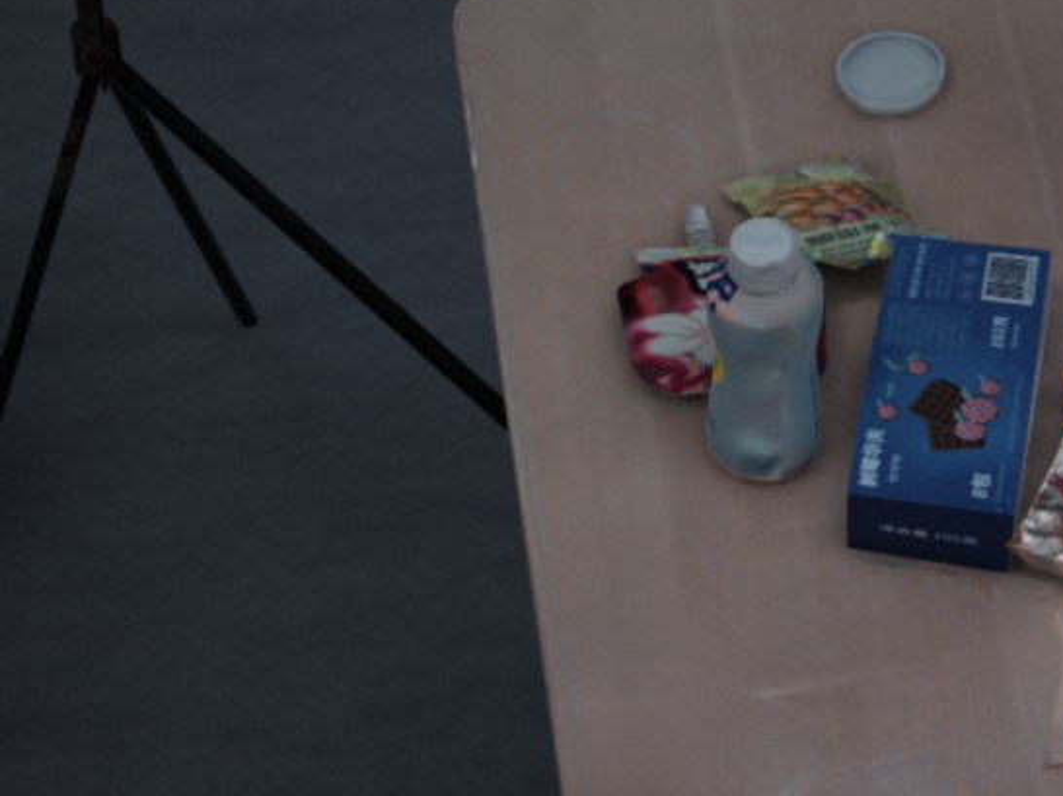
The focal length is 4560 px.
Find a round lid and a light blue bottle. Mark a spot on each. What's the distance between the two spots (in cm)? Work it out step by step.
Round lid: pixel (896, 88), depth: about 292.0 cm
Light blue bottle: pixel (748, 399), depth: about 265.3 cm
Offset across the image: about 21.9 cm
Depth offset = 292.0 - 265.3 = 26.7 cm
Straight-line distance = sqrt(offset across the image^2 + depth offset^2) = sqrt(21.9^2 + 26.7^2) = 34.5 cm
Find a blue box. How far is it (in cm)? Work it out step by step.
Position in the image: (945, 316)
Opposite edges: (864, 385), (1033, 413)
Size in the image = sqrt((1033 - 864)^2 + (413 - 385)^2) = 171 px
Real size: about 10.1 cm
Depth = focal length * real size / size in the image = 4560 * 10.1 / 171 = 269.3 cm
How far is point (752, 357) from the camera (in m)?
2.620
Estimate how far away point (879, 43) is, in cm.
294.8
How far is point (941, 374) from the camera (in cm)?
268.9
